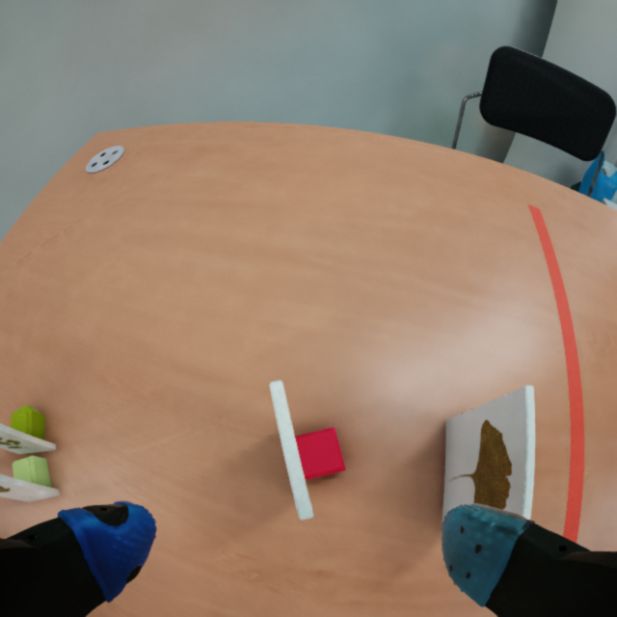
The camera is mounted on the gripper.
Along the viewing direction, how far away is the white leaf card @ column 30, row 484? ~0.156 meters
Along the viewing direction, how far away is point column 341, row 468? ~0.191 meters
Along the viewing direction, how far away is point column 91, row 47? ~0.399 meters
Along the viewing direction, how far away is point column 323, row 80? ~0.749 meters
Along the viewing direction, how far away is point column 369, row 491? ~0.200 meters
